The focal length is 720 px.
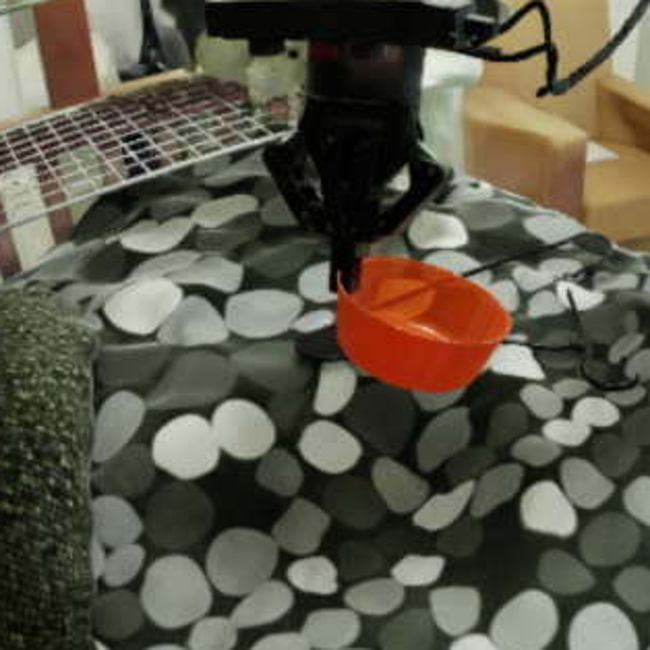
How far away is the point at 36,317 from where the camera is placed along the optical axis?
577 mm

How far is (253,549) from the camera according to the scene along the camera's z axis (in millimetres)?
479

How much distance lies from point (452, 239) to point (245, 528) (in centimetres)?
44.5

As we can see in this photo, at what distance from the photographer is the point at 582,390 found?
567mm

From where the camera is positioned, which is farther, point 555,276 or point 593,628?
point 555,276

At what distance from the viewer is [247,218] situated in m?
0.86

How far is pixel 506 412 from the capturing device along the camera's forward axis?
55.2 cm

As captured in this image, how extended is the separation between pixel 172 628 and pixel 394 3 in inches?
15.22

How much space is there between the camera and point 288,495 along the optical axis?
52.0 centimetres

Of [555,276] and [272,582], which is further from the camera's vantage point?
[555,276]

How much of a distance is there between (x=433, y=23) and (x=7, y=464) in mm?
350

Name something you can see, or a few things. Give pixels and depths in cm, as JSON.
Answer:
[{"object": "red bowl", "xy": [444, 321], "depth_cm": 52.0}]

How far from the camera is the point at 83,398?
0.52 m

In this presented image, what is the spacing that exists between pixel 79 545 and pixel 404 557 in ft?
0.72

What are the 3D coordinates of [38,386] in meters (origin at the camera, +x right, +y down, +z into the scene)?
(-0.207, 0.040, 0.490)

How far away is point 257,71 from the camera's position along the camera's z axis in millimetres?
760

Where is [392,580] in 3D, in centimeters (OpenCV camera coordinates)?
(4.2, 16.7, 44.9)

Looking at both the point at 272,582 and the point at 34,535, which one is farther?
the point at 272,582
